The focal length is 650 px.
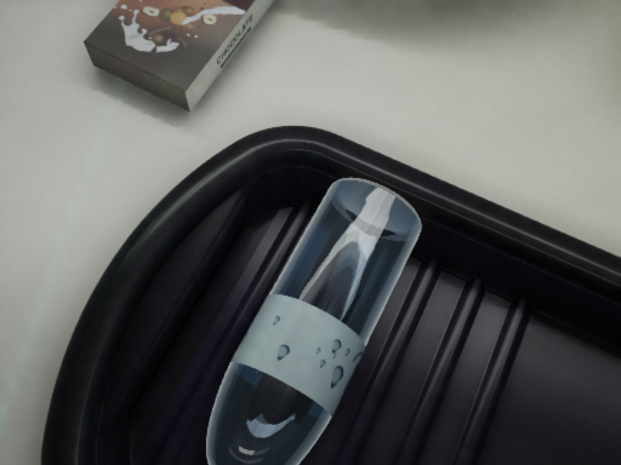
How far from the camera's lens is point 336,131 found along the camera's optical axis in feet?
0.881

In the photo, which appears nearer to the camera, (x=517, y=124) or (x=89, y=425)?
(x=89, y=425)

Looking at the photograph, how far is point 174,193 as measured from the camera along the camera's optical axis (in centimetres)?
22.3

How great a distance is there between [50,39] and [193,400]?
0.171 meters

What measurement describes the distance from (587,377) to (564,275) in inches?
1.51

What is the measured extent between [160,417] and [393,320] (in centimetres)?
8.6

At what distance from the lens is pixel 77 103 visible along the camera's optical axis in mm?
270

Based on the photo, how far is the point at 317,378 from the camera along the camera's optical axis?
0.627ft

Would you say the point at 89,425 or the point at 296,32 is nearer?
the point at 89,425

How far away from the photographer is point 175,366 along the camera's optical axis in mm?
225

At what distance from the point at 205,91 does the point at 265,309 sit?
0.360ft

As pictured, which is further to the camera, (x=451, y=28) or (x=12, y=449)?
(x=451, y=28)

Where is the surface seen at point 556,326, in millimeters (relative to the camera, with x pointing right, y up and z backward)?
(88, -34, -235)

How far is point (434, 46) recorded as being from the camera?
0.945ft

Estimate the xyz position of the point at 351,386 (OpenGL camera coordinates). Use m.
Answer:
(0.014, -0.053, -0.222)

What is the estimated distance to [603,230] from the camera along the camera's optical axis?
25.4 centimetres

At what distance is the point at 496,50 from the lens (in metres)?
0.288
